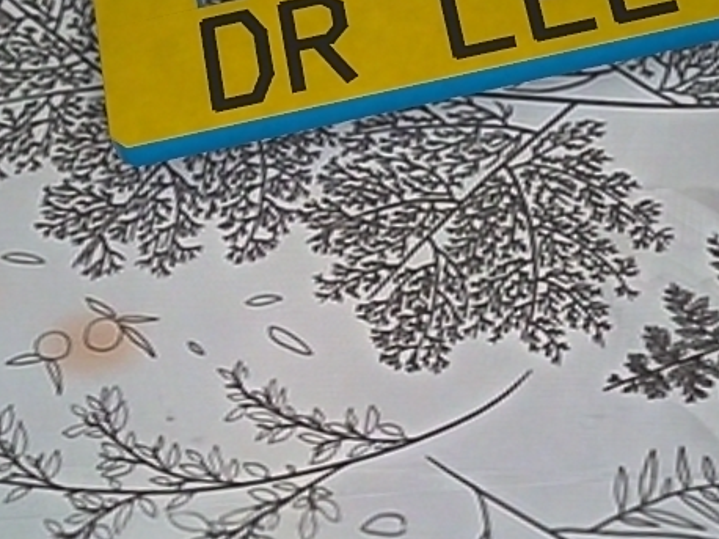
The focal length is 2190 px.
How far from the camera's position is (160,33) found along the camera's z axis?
15.89 inches

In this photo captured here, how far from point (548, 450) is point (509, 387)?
0.044 feet

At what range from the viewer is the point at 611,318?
1.205 feet

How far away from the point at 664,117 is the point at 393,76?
0.049 metres

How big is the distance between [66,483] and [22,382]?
22mm

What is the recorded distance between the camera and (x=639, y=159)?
15.06 inches

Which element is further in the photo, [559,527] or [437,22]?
[437,22]

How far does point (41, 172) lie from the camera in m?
0.401

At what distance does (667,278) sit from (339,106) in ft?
0.221

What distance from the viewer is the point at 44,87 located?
0.411 m

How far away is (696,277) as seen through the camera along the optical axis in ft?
1.209

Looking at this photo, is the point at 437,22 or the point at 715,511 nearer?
the point at 715,511

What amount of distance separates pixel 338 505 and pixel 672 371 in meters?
0.059

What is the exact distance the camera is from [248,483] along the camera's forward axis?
0.362 m

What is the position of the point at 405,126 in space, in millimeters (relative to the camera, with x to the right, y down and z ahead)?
(8, -26, 394)

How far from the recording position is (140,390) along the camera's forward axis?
0.374 m

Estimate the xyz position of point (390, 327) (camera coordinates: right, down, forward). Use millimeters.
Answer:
(5, 10, 373)

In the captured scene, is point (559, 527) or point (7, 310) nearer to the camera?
point (559, 527)

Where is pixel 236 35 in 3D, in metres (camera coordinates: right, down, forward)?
(-0.023, -0.043, 0.401)

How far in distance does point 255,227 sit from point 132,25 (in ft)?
0.157

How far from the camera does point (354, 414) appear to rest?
14.39 inches
